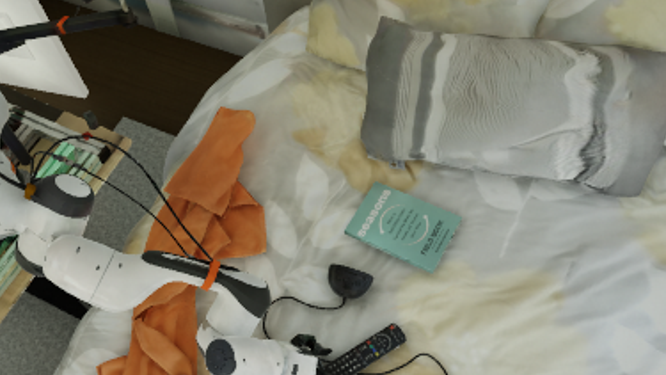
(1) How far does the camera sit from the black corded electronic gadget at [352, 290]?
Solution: approx. 1.58 metres
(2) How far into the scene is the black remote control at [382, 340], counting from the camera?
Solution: approx. 1.53 metres
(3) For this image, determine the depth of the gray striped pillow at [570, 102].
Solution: approx. 1.58 metres
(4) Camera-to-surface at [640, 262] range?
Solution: approx. 1.60 metres
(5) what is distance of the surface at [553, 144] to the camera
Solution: approx. 1.59 metres
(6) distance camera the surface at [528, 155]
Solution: approx. 1.61 metres
